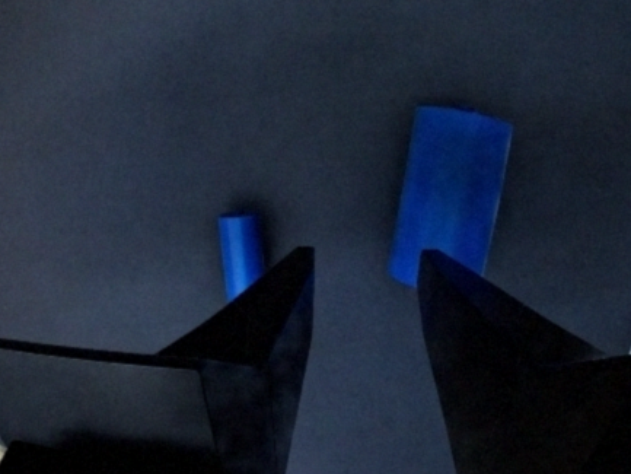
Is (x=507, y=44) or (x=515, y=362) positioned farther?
(x=507, y=44)

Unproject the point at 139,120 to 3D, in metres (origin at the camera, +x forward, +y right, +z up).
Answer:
(0.166, -0.068, 0.046)

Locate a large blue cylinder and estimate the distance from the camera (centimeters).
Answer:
(458,175), 13.4 centimeters

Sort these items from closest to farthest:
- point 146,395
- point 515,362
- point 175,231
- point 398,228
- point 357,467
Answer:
point 146,395, point 515,362, point 398,228, point 175,231, point 357,467

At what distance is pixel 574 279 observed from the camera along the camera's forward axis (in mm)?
173

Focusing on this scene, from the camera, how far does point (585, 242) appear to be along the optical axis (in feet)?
0.555

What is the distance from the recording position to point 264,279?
0.086 m

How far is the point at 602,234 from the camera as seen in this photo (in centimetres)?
16.8

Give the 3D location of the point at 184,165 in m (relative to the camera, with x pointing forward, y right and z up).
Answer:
(0.169, -0.050, 0.027)

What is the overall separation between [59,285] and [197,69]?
110 mm

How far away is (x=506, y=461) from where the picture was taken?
0.196 ft

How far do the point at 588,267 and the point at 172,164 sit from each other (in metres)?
0.175

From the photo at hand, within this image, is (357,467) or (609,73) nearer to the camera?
(609,73)

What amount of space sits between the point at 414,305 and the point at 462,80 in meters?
0.089

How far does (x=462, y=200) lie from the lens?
135 millimetres

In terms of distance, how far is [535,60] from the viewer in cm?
15.6

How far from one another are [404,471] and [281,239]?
12.4cm

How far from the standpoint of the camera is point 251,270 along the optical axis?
0.162 metres
